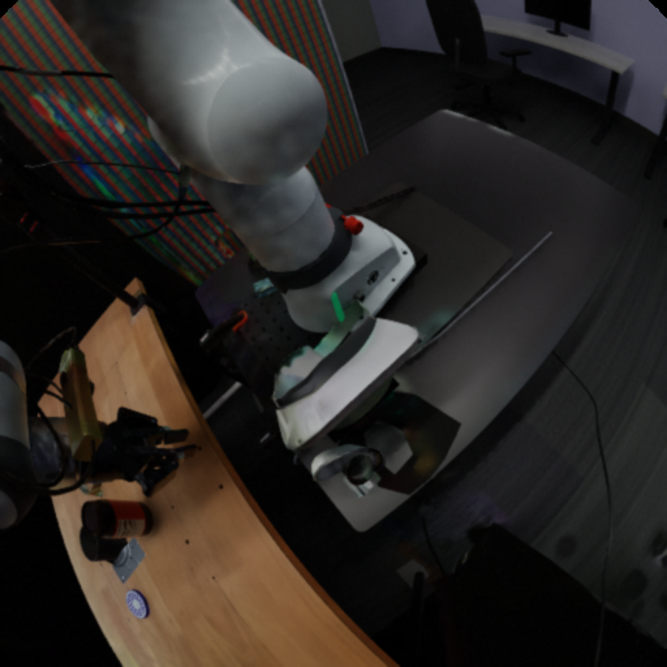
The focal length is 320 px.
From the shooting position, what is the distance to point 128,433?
33.1 cm

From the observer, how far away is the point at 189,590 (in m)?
0.377

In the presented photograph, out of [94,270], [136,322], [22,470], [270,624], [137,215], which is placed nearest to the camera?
[22,470]

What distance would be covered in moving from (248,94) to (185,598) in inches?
26.59

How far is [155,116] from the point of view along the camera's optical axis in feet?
0.525

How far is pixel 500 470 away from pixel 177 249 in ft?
4.968

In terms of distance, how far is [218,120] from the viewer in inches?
5.79

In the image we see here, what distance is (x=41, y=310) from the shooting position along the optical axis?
0.616 meters

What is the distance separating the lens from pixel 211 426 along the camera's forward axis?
1474 mm

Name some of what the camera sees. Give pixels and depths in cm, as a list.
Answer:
- cylindrical food container (123, 515): 38.7 cm
- white curved gadget (331, 394): 24.6 cm

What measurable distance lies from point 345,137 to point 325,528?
1.639 m

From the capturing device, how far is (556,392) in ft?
3.562

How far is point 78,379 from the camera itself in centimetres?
25.4

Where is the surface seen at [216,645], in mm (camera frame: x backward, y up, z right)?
(-321, -527, -197)

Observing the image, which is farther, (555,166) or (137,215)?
(555,166)

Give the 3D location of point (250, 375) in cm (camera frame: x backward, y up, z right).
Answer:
(-54.3, -7.5, -14.6)

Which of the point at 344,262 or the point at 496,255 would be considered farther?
the point at 496,255

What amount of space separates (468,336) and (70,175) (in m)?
1.127
